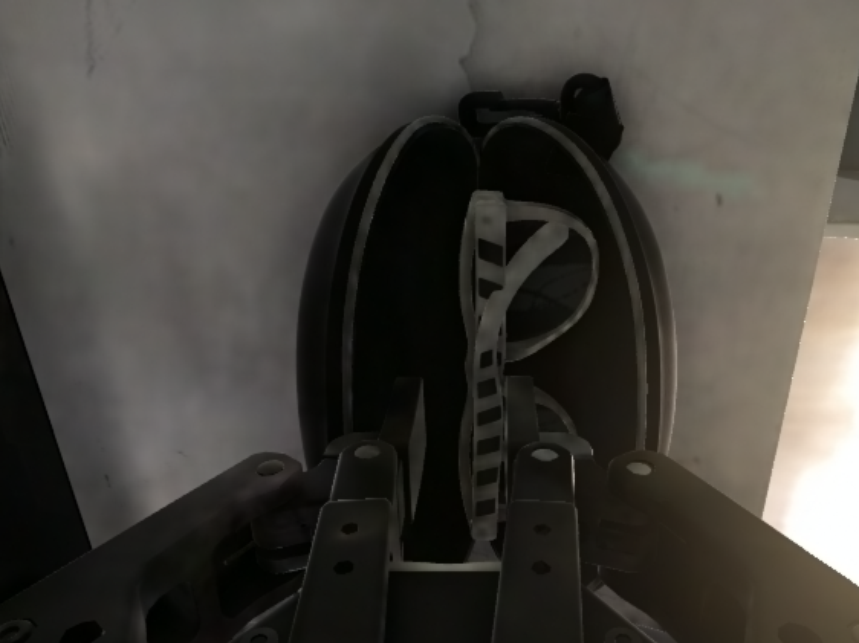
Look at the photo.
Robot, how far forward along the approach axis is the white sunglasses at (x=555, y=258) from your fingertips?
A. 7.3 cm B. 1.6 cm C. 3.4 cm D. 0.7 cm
C
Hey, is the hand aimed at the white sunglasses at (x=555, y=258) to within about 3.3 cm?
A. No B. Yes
A
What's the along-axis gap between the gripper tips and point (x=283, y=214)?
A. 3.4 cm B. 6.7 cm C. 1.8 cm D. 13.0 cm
B
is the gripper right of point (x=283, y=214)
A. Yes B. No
A
